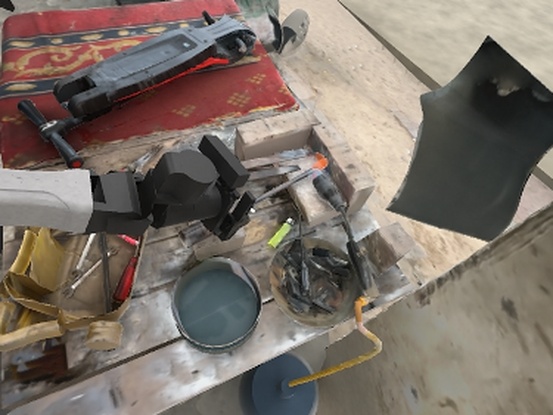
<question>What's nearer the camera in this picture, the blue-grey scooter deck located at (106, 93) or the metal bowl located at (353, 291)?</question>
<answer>The metal bowl.</answer>
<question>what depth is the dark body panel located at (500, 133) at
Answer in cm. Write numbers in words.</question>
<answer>Sixty-five centimetres.</answer>
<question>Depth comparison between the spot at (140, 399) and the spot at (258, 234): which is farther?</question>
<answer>The spot at (258, 234).</answer>
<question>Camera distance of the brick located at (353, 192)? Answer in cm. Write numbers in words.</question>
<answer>Seventy-two centimetres.</answer>
